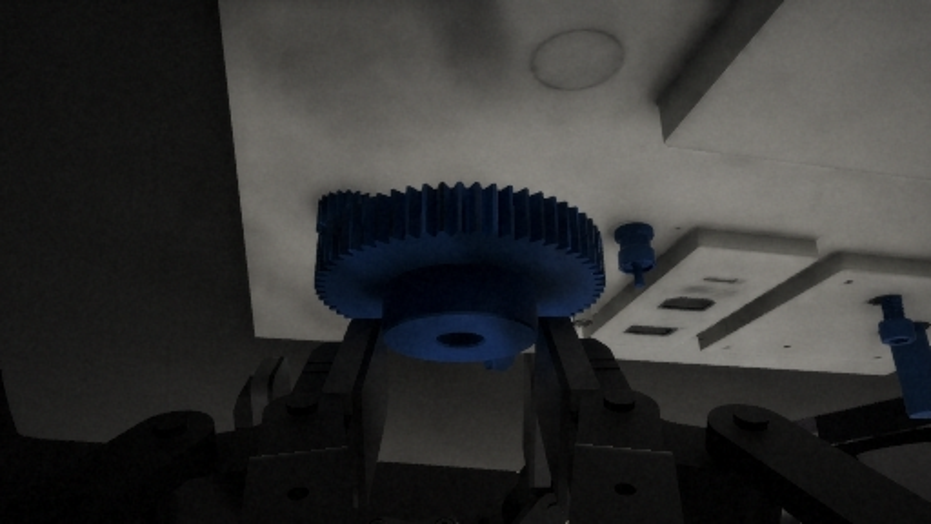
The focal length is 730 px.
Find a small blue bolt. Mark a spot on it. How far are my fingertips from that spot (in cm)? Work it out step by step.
Where the fingertips would meet: at (461, 371), depth ≈ 15.2 cm
Small blue bolt: at (893, 330), depth ≈ 30.0 cm
Ahead = object depth - fingertip depth = 30.0 - 15.2 = 14.8 cm
Right of the fingertips ≈ 17.7 cm
Down from the fingertips ≈ 0.5 cm
Straight-line distance = sqrt(ahead^2 + right^2 + down^2) = sqrt(14.8^2 + 17.7^2 + 0.5^2) = 23.1 cm
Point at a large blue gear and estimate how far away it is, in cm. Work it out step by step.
Position in the image: (400, 253)
Edge pixels: (315, 272), (605, 272)
Size in the image = 605 - 315 = 290 px
True size ≈ 5.9 cm
Distance = focal length * true size / size in the image = 730 * 5.9 / 290 = 14.9 cm
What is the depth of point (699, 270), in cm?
28.1
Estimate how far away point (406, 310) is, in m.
0.142
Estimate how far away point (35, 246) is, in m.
0.293
